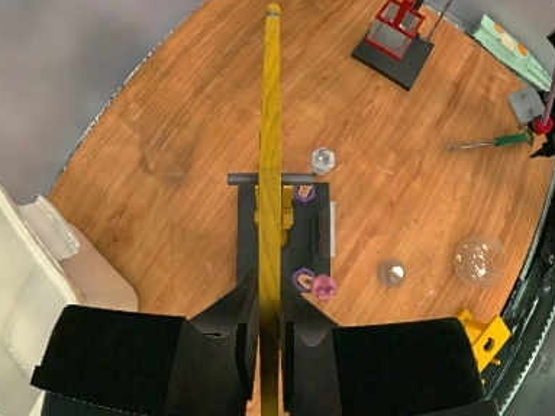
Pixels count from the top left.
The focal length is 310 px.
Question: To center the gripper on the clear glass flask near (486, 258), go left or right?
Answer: right

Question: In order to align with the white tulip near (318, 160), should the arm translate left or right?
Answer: right

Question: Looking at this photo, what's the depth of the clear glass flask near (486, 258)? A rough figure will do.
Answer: 0.34 m

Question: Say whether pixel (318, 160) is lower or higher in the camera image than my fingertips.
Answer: higher

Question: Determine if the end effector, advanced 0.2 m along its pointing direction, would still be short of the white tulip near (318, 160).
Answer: no

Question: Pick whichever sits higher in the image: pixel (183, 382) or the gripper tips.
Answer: the gripper tips

